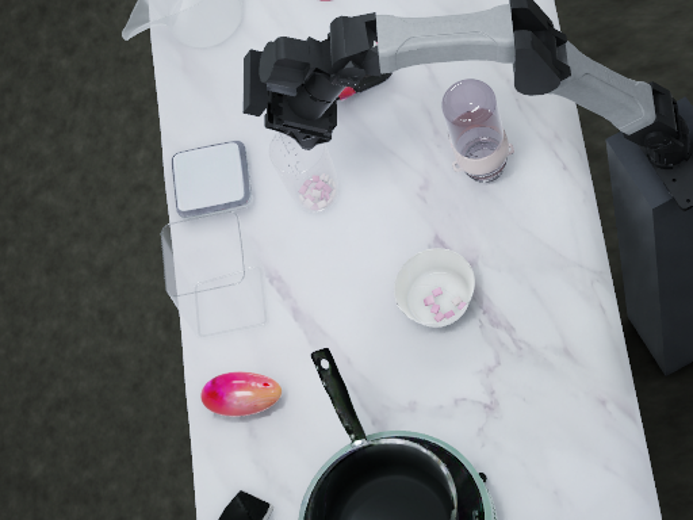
From the lens, the small white bowl seen at (450, 275) is about 2.6 m away.
Point (73, 412) sits 3.4 m from the camera.
The scene depth at the clear holder seen at (214, 298) is 2.5 m.
